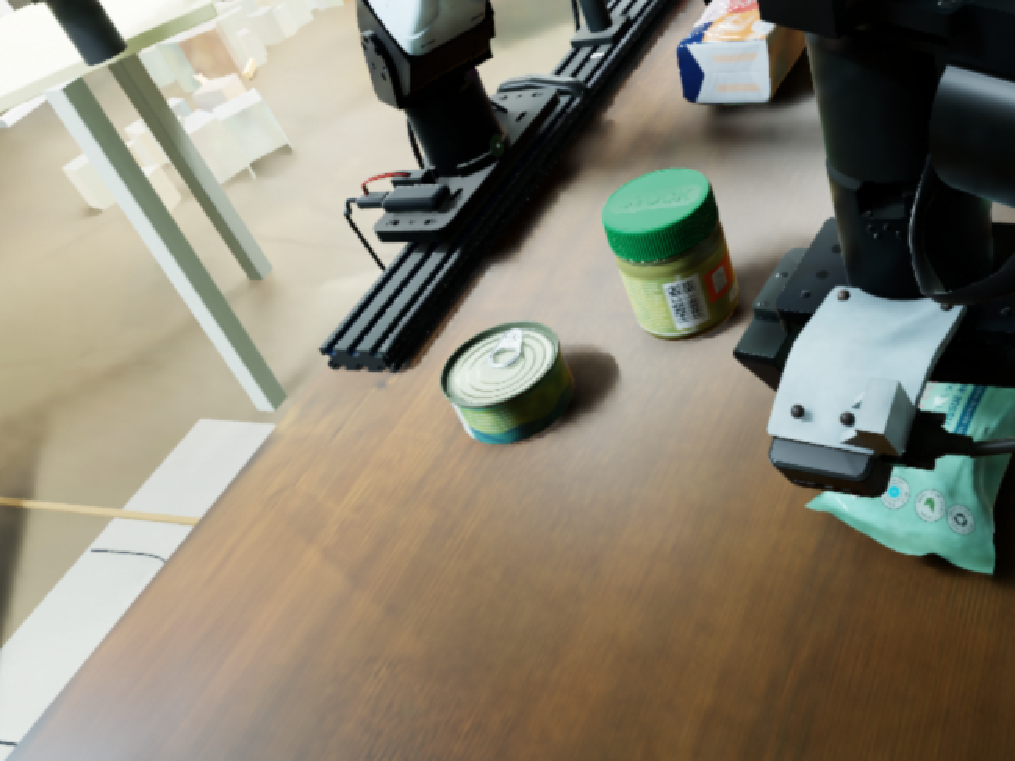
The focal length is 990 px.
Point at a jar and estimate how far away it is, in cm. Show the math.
Pixel: (679, 302)
Endpoints: (632, 304), (733, 269)
Size in the image = sqrt((733 - 632)**2 + (304 - 269)**2) = 107 px
Real size ~ 6.4 cm
Depth = focal length * real size / size in the image = 990 * 6.4 / 107 = 59.2 cm
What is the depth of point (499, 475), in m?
0.572
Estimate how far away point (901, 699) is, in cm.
40.2
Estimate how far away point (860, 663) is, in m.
0.419
